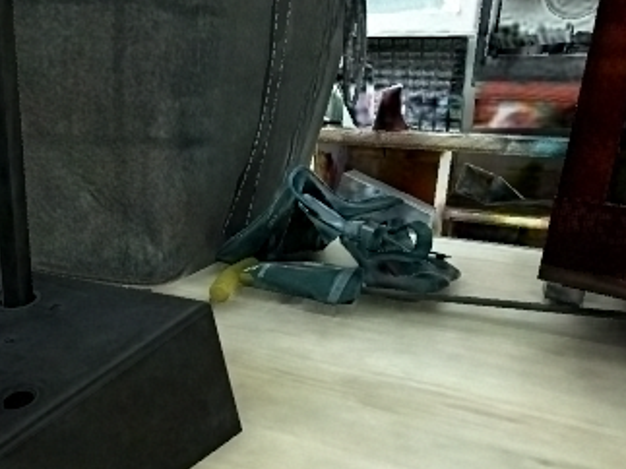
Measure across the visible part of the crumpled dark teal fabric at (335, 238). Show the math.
Physical size ≈ 14.3 cm
Edge pixels: (254, 221), (453, 265)
Size in pixels = √((453 - 254)² + (265 - 221)²) = 204 px
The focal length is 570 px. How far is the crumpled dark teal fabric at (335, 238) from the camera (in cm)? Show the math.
Depth = focal length × physical size / size in pixels = 570 × 14.3 / 204 = 40.0 cm
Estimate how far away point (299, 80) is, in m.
0.46
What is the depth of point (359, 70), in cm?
51.9
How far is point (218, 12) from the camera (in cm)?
35.4
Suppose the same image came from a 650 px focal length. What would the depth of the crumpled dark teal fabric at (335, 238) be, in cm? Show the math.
Depth = focal length × physical size / size in pixels = 650 × 14.3 / 204 = 45.6 cm
